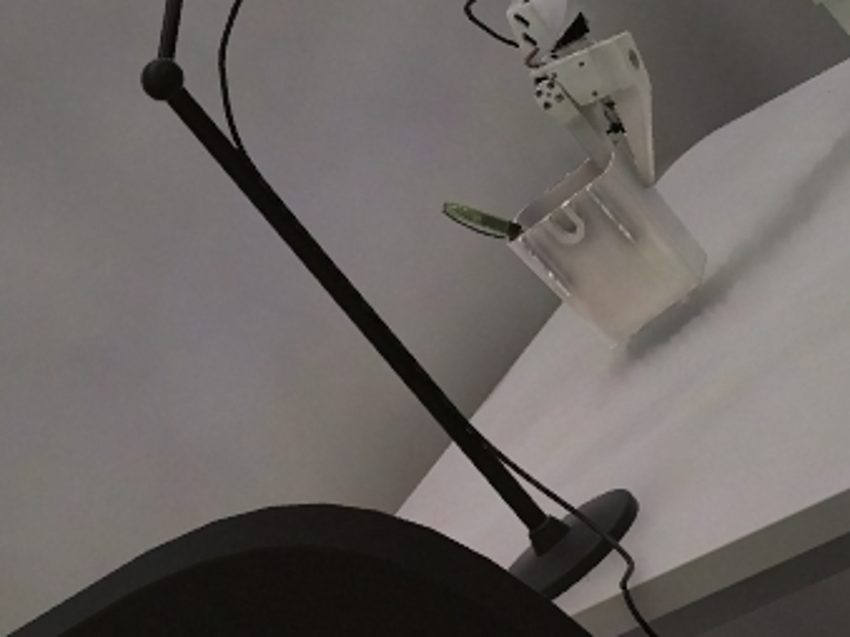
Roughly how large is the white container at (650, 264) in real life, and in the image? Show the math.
True size ~ 11.6 cm
Edge pixels: (556, 183), (659, 315)
Apparent size = sqrt((659 - 556)**2 + (315 - 183)**2) = 167 px
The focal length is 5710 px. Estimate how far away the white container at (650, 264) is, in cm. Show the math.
Distance = focal length * true size / apparent size = 5710 * 11.6 / 167 = 396.6 cm
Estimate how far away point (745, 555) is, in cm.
327.6
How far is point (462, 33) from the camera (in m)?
4.108
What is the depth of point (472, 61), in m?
4.106
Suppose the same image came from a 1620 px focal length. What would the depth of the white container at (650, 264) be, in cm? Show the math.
Distance = focal length * true size / apparent size = 1620 * 11.6 / 167 = 112.5 cm
